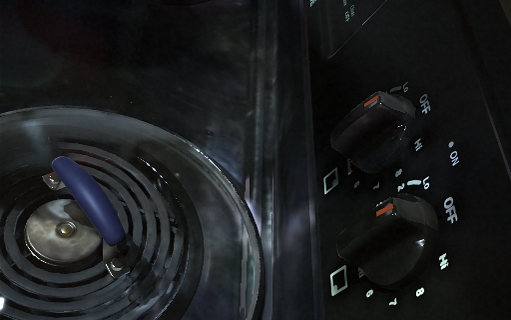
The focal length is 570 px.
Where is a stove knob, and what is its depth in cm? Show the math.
Position in the image: (369, 139)
Edge pixels: (352, 161), (402, 97)
Size in pixels = √((402 − 352)² + (161 − 97)²) = 81 px
Actual size ≈ 4.9 cm
Distance = focal length × actual size ÷ size in pixels = 570 × 4.9 ÷ 81 = 34.5 cm
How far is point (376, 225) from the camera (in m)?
0.28
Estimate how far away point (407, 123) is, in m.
0.32
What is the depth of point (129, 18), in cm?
68.5
